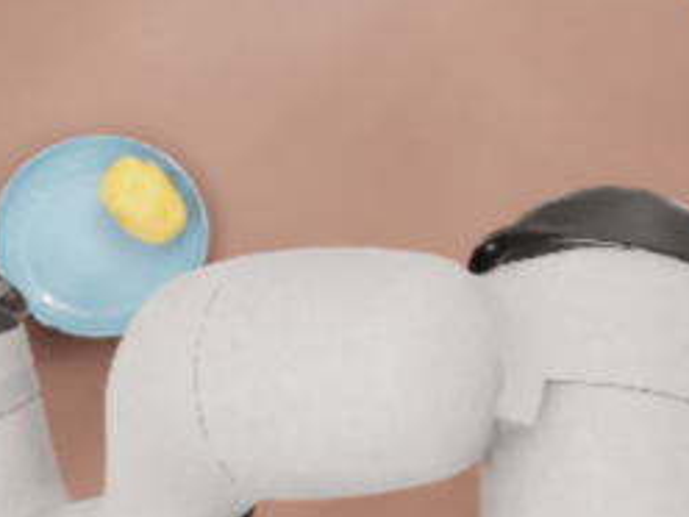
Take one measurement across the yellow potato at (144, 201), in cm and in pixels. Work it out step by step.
True size ≈ 9.2 cm
Opposite edges: (109, 166), (177, 234)
Apparent size = √((177 − 109)² + (234 − 166)²) = 96 px
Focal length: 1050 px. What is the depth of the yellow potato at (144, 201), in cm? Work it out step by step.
Distance from the camera = focal length × true size / apparent size = 1050 × 9.2 / 96 = 100.6 cm
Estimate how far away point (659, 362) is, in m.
0.43
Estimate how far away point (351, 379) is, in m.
0.40
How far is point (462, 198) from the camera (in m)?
1.14
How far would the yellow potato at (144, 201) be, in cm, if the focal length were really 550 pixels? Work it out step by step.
Distance from the camera = focal length × true size / apparent size = 550 × 9.2 / 96 = 52.7 cm
